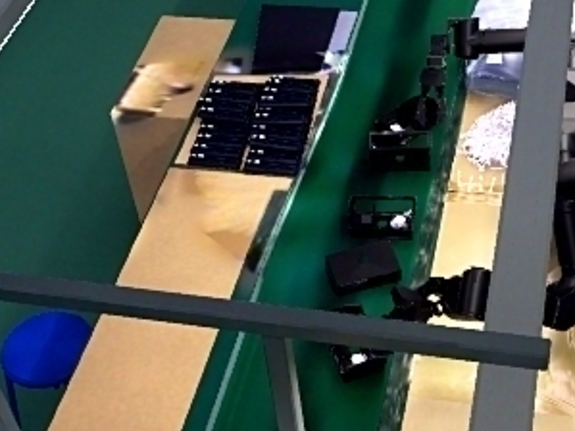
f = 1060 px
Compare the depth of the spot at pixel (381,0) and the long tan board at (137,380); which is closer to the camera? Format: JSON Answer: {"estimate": "long tan board at (137,380)"}
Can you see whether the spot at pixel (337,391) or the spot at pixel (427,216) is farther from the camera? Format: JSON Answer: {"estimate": "spot at pixel (427,216)"}
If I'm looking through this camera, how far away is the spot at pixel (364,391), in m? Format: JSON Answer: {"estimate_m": 2.75}
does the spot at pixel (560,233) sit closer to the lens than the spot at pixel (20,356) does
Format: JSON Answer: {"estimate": true}
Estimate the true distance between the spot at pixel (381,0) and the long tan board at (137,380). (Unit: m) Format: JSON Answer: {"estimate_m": 1.90}
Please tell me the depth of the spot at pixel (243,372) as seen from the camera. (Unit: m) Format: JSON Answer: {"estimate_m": 2.84}
